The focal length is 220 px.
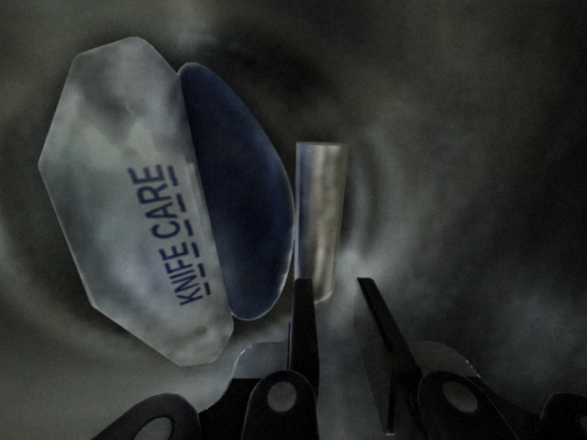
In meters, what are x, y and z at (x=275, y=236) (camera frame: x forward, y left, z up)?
(0.098, 0.007, -0.007)

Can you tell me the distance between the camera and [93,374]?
95 millimetres

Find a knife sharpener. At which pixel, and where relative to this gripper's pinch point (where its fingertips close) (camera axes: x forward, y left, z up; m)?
[196, 232], offset (-0.003, 0.050, 0.027)

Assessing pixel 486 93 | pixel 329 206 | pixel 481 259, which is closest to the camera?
pixel 486 93

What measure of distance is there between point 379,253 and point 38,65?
138 mm

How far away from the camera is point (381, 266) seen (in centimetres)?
10.6

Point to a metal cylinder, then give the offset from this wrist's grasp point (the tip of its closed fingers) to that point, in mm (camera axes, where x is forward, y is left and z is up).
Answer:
[312, 250], offset (14, 7, 17)

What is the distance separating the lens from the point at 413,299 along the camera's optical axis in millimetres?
89

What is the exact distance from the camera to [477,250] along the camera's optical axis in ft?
0.213

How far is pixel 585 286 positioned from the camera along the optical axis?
4.5 centimetres

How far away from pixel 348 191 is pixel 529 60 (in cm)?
8.2

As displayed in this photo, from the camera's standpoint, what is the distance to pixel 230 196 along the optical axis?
0.083 metres

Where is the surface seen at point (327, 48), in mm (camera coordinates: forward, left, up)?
(63, -10, 50)

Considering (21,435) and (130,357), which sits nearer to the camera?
(21,435)

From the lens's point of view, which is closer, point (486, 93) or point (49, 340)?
point (486, 93)

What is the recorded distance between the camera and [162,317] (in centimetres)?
8.6

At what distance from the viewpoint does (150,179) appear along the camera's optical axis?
0.068 metres

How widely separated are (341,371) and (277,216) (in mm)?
79

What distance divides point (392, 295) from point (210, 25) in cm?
12.3
